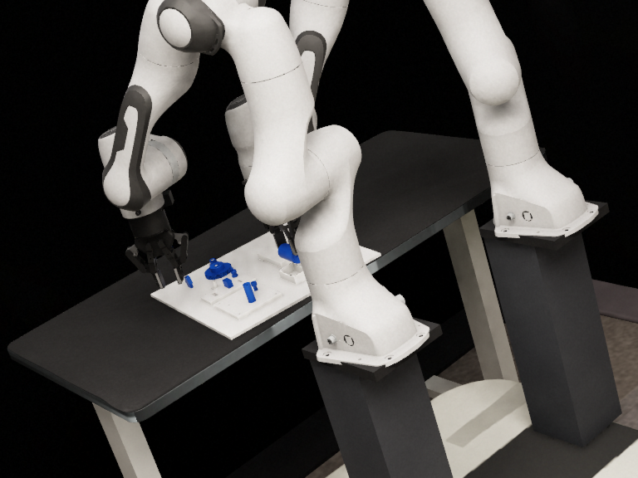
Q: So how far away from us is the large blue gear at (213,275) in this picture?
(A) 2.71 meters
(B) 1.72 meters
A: A
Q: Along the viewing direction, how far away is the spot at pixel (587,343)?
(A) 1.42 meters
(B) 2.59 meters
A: B
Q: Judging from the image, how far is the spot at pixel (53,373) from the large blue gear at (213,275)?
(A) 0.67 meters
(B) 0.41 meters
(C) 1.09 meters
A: B
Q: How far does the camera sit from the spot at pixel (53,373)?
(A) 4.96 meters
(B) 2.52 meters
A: B
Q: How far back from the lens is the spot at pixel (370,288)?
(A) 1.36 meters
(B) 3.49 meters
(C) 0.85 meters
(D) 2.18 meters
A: D
